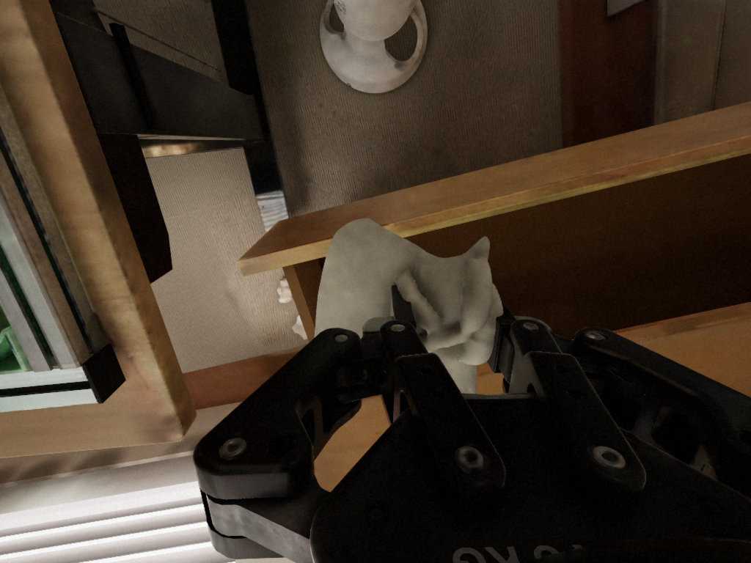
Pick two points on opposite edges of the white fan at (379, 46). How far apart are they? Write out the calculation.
Physical span ≈ 24.4 cm
Edge pixels: (322, 46), (426, 46)
Span in pixels = 426 - 322 = 104 px
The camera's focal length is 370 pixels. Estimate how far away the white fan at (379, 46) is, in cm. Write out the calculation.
Distance from the camera = focal length · physical span / span in pixels = 370 · 24.4 / 104 = 86.8 cm
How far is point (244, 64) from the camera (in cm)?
80.6
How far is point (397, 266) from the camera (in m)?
0.16
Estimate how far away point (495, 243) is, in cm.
54.2
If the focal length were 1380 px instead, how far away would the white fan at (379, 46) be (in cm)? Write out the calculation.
Distance from the camera = focal length · physical span / span in pixels = 1380 · 24.4 / 104 = 323.8 cm
